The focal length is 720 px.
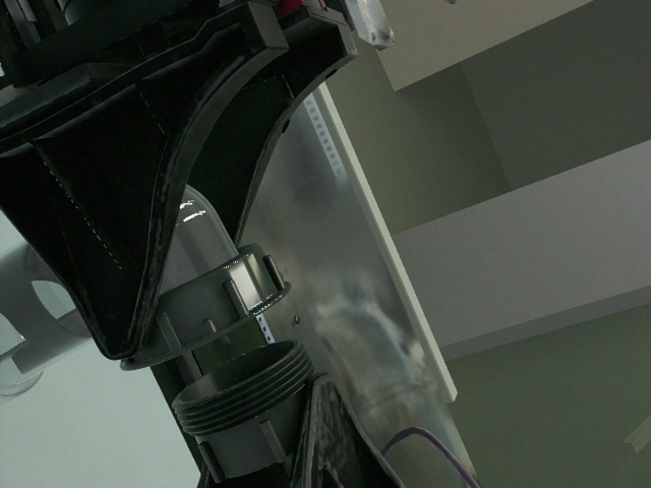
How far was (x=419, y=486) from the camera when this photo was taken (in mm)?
874

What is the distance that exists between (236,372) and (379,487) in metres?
0.078

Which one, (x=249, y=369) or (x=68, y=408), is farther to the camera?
(x=68, y=408)

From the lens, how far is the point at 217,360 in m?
0.592

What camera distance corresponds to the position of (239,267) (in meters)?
0.247

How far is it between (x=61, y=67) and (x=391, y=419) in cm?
71.5

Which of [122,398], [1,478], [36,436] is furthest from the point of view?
[122,398]

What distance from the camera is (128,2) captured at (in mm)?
211

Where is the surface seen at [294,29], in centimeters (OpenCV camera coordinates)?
(-1.0, -7.2, 24.3)

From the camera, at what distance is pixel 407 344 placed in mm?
1002

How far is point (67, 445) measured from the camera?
43.2cm

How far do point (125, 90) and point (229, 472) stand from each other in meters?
0.146

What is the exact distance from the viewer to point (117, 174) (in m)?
0.223

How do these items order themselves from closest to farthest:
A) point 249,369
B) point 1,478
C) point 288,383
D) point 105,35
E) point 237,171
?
1. point 105,35
2. point 288,383
3. point 237,171
4. point 249,369
5. point 1,478

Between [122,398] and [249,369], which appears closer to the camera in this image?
[249,369]

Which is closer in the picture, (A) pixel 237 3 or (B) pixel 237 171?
(A) pixel 237 3

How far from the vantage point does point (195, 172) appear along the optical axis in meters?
0.294

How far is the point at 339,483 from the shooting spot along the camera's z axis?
0.260m

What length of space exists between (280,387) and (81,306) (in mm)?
76

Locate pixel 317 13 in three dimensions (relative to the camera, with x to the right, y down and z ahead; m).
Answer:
(-0.003, -0.077, 0.242)

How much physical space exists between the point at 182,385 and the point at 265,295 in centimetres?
34.7

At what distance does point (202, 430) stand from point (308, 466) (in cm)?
4.1

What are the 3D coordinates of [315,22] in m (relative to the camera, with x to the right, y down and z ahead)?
(-0.003, -0.075, 0.246)
